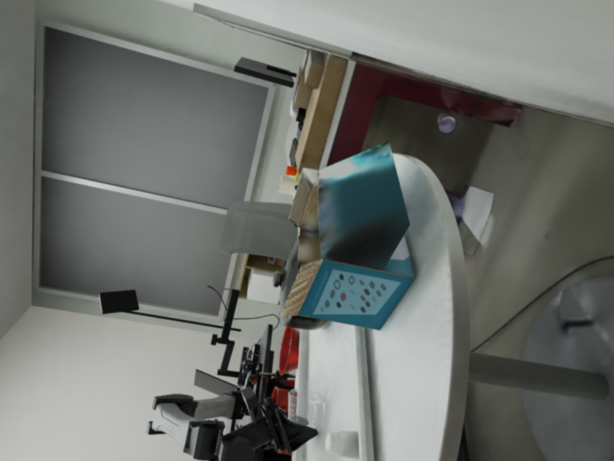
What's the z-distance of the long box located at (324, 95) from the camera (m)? 1.61 m
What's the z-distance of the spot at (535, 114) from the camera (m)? 1.61 m
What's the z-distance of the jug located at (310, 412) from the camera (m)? 0.99 m
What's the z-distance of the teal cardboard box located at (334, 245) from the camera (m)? 0.64 m
